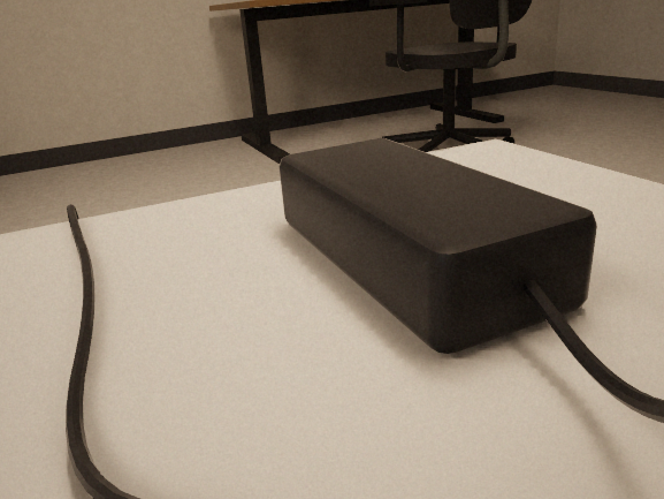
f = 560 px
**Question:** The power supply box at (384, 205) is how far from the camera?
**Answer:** Roughly 7.0 in from the viewpoint.

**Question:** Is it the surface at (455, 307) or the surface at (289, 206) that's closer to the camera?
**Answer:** The closer one is the surface at (455, 307).

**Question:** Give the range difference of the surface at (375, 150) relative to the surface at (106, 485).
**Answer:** The gap is 5.4 in.

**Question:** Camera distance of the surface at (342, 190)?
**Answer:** Depth: 7.8 in.

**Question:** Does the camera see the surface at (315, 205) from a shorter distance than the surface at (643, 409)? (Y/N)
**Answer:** N

